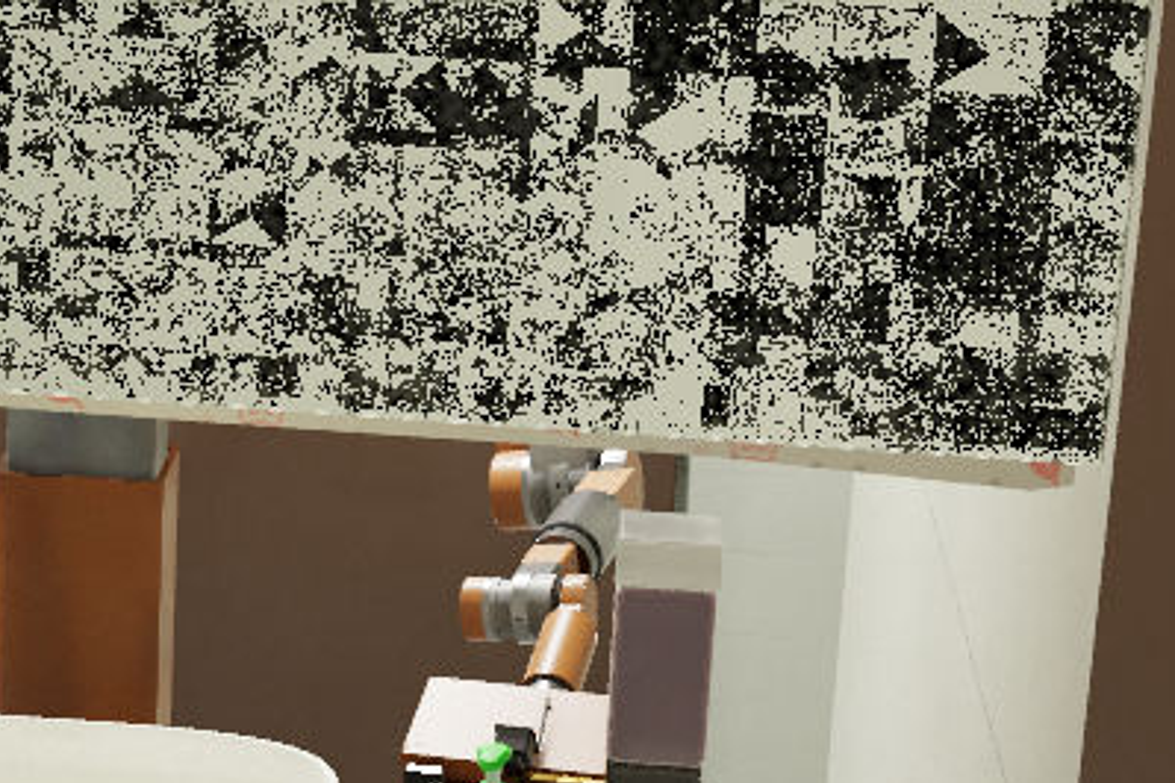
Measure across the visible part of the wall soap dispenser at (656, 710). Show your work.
Physical size ≈ 5.7 cm
Endpoints: (606, 707), (709, 714)
Size in pixels = sqrt((709 - 606)^2 + (714 - 707)^2) = 103 px
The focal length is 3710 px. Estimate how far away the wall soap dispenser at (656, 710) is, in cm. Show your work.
Depth = focal length * physical size / size in pixels = 3710 * 5.7 / 103 = 205.3 cm
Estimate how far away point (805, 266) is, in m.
1.988
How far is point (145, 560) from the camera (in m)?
3.085
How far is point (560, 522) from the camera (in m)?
2.766
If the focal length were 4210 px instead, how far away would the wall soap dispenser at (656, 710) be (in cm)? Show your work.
Depth = focal length * physical size / size in pixels = 4210 * 5.7 / 103 = 233.0 cm
